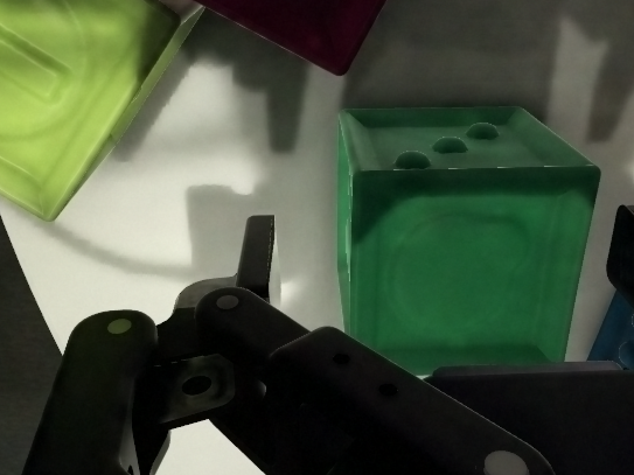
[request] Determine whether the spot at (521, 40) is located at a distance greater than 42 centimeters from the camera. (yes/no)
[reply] no
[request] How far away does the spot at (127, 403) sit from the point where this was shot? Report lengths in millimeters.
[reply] 93 millimeters
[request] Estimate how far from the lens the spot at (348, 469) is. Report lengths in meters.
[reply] 0.083 meters
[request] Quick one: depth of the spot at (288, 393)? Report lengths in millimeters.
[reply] 95 millimeters
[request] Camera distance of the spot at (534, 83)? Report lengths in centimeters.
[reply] 17.7 centimeters
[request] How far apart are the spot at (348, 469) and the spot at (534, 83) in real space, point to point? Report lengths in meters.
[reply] 0.133 meters
